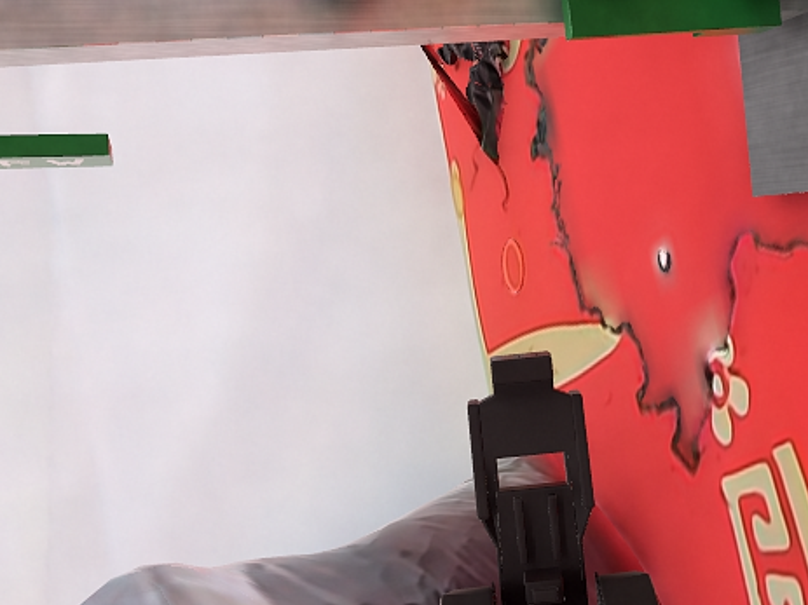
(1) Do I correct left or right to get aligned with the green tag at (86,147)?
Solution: left
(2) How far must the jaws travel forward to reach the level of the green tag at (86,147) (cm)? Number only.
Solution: 9.6
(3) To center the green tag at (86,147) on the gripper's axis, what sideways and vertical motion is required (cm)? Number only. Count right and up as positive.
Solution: (-9.6, 5.2)
